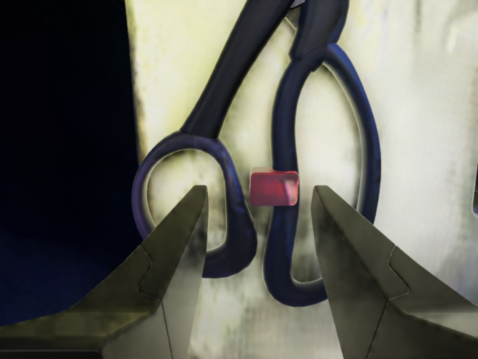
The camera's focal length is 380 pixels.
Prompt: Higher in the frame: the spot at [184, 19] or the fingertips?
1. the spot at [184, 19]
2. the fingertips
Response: 1. the spot at [184, 19]

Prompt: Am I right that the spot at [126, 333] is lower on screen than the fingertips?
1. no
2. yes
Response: 2. yes

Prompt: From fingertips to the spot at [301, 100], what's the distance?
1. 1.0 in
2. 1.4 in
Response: 2. 1.4 in

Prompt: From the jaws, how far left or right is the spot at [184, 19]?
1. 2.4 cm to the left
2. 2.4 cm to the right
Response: 1. 2.4 cm to the left

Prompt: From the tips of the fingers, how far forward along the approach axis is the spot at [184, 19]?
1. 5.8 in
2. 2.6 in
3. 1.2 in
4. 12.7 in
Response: 3. 1.2 in

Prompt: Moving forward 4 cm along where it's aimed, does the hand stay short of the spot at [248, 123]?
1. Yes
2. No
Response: 2. No

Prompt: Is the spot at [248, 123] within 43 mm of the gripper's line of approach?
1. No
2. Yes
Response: 2. Yes

